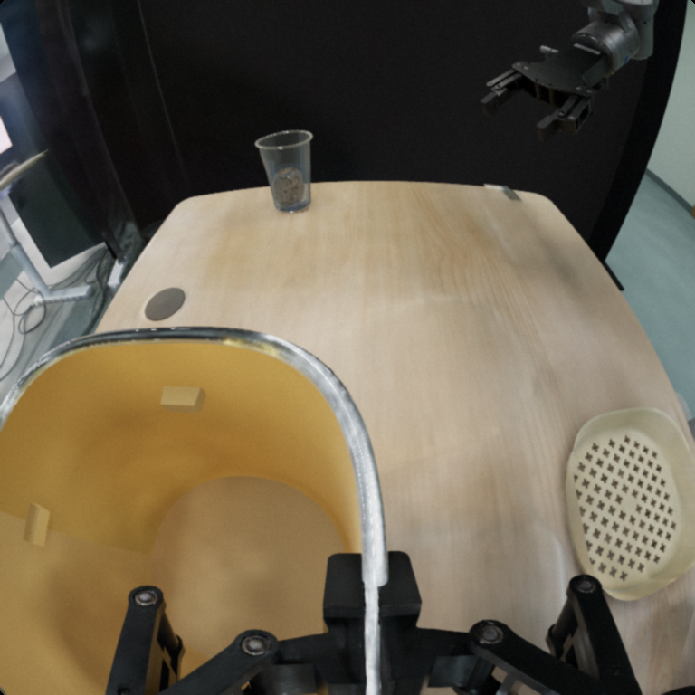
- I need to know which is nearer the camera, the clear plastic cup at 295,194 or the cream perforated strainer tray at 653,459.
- the cream perforated strainer tray
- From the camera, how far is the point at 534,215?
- 40.0 centimeters
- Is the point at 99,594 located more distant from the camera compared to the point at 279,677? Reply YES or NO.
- YES
